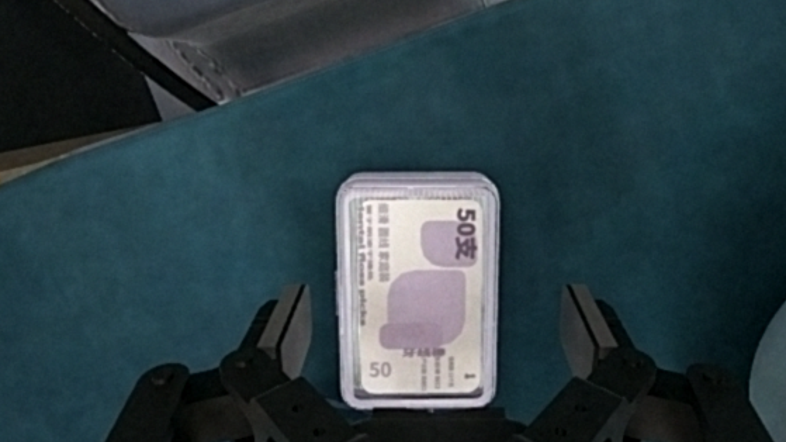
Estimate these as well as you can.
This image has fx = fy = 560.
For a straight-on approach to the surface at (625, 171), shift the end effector 7.5cm to the right and 3.5cm up.
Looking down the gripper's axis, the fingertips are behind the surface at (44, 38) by 23.5cm.
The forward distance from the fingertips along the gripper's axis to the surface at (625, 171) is 3.6cm.
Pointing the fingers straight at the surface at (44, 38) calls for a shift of 27.5cm to the left and 6.9cm up.
